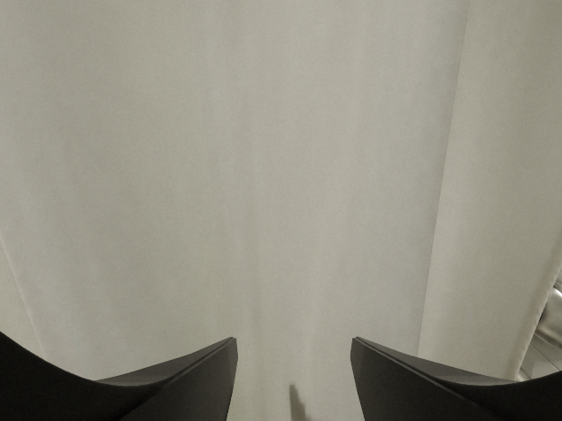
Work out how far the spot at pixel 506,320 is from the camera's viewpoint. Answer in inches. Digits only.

8.5

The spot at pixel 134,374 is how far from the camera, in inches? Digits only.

2.4

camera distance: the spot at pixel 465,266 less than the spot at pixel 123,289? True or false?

false

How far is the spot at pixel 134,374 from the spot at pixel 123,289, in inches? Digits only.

5.0

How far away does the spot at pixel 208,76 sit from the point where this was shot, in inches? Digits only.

7.8

